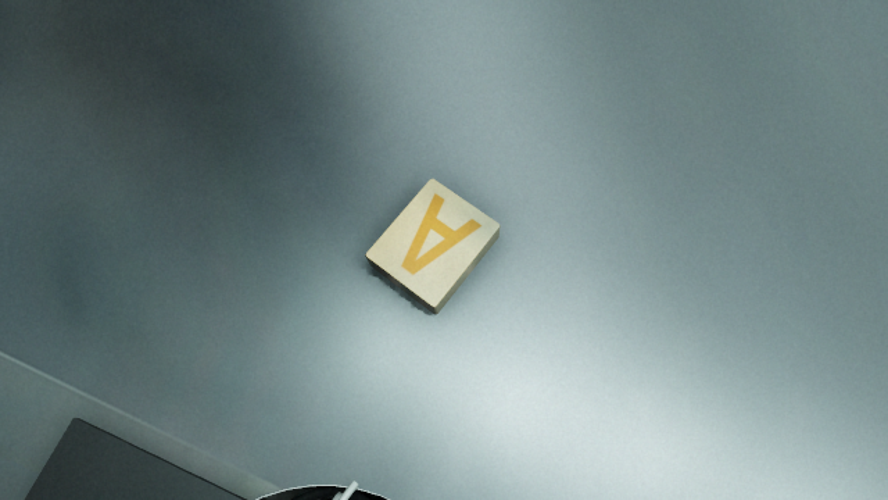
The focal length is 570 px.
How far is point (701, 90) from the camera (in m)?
0.208
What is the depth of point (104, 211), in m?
0.201
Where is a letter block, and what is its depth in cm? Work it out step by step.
Position in the image: (454, 234)
Opposite edges: (399, 287), (467, 201)
Apparent size = √((467 - 399)² + (287 - 201)²) = 110 px
Real size ≈ 3.5 cm
Depth = focal length · real size / apparent size = 570 · 3.5 / 110 = 18.1 cm
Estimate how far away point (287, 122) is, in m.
0.211
